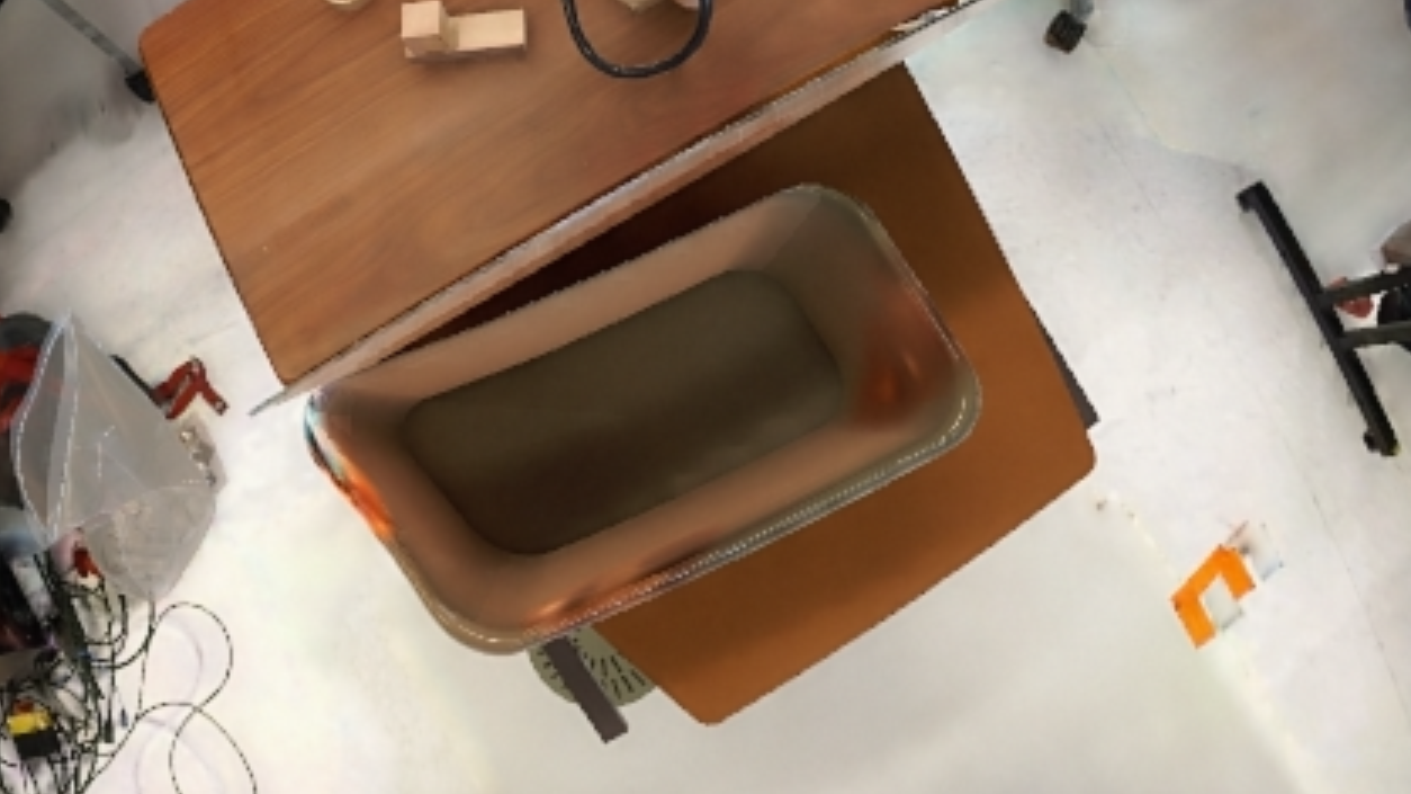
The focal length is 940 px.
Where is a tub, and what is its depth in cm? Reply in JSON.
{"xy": [626, 478], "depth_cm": 75.9}
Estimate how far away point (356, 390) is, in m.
0.648
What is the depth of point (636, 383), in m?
0.772
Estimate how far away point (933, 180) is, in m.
0.816
